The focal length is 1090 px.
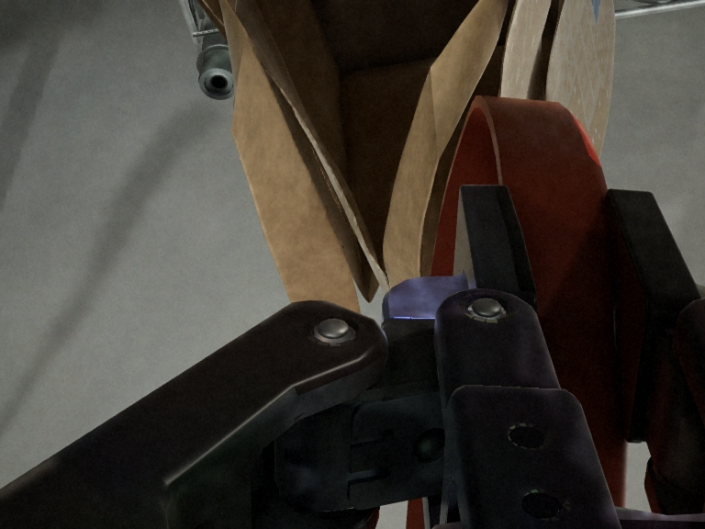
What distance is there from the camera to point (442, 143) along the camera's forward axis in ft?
0.932

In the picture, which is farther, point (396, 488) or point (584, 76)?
point (584, 76)

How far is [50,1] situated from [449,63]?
937mm

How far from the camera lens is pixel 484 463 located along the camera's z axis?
9.2cm

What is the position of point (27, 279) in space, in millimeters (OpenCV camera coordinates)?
(-248, 12, 827)

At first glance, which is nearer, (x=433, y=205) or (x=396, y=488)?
(x=396, y=488)

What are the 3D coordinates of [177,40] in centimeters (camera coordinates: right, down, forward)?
(-16.3, -20.9, 101.7)

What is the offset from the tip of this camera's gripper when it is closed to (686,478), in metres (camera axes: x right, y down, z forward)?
(0.009, 0.028, -0.041)

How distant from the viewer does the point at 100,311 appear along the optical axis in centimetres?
78.1

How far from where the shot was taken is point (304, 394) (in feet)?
0.361

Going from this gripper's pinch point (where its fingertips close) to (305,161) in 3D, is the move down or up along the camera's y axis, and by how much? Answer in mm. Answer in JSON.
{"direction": "up", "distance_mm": 46}

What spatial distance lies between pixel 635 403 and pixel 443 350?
0.035 m

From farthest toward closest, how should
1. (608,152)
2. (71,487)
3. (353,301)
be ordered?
(608,152)
(353,301)
(71,487)

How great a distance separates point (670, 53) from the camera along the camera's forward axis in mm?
821

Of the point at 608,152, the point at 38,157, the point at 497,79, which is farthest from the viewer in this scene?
the point at 38,157

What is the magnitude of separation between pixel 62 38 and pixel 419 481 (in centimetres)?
102.7

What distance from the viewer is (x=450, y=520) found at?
103 millimetres

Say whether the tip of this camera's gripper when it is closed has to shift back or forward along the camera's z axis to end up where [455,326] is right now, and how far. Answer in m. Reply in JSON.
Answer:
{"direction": "back", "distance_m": 0.050}

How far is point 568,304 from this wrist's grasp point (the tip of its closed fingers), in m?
0.021

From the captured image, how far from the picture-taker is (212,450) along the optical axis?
100 mm

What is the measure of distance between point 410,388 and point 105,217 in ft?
2.512

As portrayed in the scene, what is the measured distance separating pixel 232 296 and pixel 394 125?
0.209 metres

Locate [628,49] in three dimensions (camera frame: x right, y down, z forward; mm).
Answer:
(212, -165, 838)

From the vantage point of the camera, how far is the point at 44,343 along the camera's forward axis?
0.772 metres

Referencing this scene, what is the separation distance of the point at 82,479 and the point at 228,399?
1.7cm

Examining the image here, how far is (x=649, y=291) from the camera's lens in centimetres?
13.4

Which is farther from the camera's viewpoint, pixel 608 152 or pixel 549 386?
pixel 608 152
